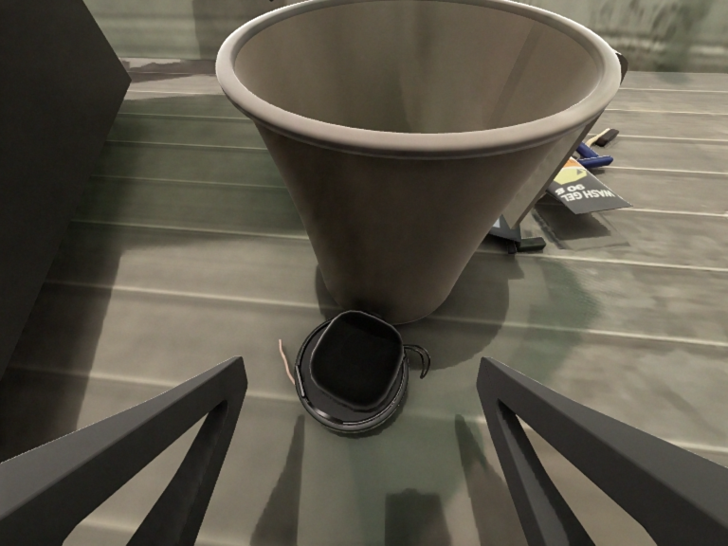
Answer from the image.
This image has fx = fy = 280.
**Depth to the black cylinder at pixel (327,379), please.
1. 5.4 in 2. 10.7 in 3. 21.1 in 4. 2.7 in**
1.

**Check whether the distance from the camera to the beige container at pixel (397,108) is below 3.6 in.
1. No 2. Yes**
1.

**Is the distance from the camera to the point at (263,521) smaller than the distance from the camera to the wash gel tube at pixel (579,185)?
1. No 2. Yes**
2.

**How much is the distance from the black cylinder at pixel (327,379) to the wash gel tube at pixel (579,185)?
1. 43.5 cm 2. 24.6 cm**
2.

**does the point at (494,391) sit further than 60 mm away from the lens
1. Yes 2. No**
1.

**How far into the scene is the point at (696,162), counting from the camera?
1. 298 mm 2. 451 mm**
1.

